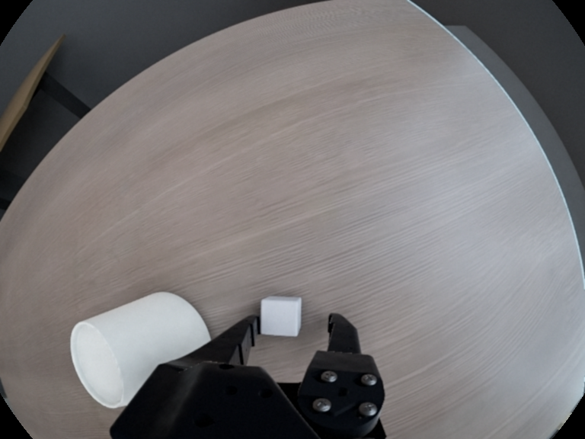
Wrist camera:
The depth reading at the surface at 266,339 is 5.2 inches.
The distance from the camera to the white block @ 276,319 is 4.5 inches.
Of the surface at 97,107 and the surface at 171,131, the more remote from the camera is the surface at 97,107.
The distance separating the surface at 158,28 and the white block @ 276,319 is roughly 74.8 inches.
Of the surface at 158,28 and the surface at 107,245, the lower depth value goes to the surface at 107,245.
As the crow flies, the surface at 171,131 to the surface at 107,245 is 4.6 inches.
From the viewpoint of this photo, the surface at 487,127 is 5.7 inches away.
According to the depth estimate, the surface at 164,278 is 5.9 inches from the camera.
